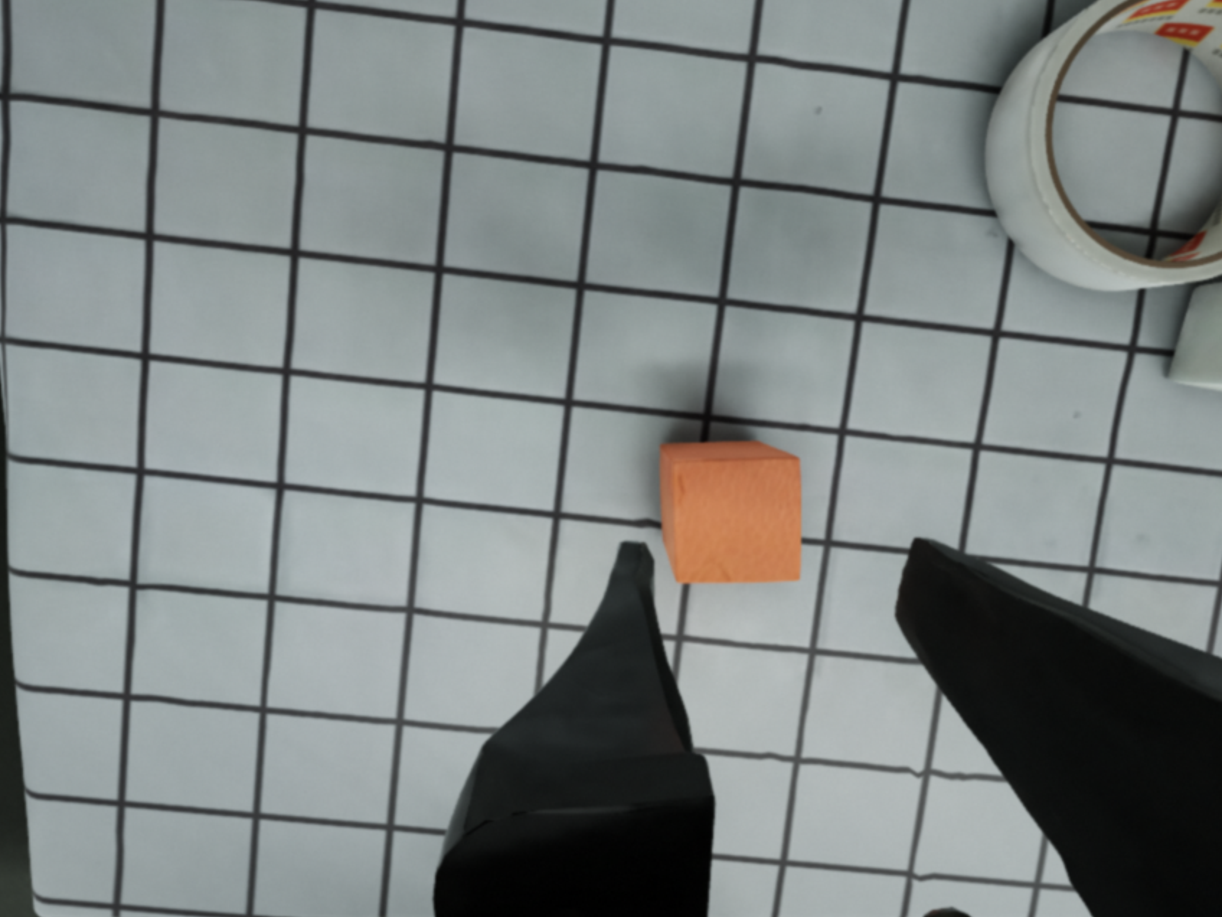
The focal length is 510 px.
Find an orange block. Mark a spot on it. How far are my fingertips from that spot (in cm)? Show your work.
Where the fingertips would meet: pixel (779, 575), depth ≈ 11.5 cm
Orange block: pixel (721, 537), depth ≈ 14.1 cm
Forward = object depth - fingertip depth = 14.1 - 11.5 = 2.6 cm
Right of the fingertips ≈ -0.7 cm
Down from the fingertips ≈ -0.1 cm
Total distance = √(forward² + right² + down²) = √(2.6² + (-0.7)² + (-0.1)²) = 2.7 cm
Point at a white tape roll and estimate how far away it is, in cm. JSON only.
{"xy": [1201, 2], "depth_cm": 15.2}
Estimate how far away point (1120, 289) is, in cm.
16.7
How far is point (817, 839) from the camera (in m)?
0.185
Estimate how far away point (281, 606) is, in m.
0.176
